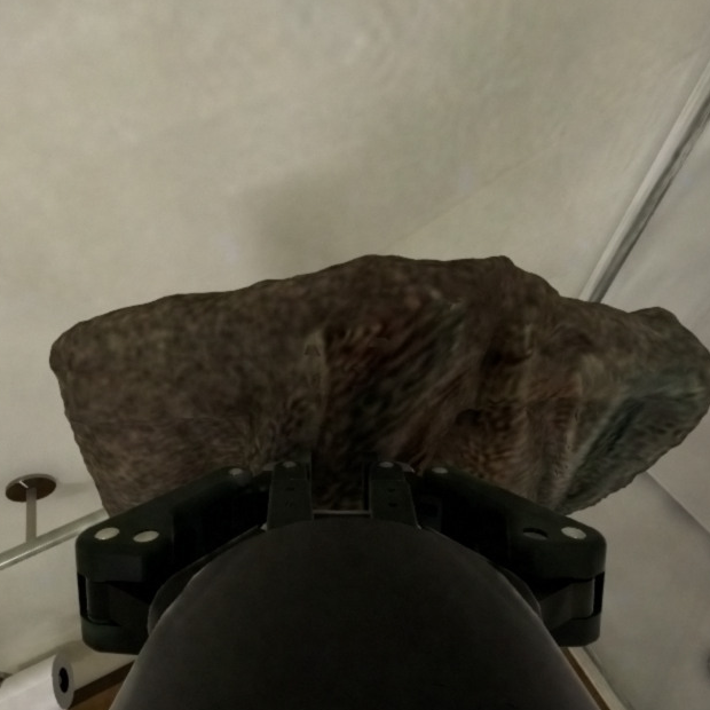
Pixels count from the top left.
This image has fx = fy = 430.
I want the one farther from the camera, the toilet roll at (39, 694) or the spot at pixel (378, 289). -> toilet roll at (39, 694)
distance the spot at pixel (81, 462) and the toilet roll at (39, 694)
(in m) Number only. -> 0.665
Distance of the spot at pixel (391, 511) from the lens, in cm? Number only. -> 11.8
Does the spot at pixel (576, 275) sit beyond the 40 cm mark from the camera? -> yes
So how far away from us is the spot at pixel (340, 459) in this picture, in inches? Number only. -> 7.1
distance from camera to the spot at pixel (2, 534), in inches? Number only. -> 24.0
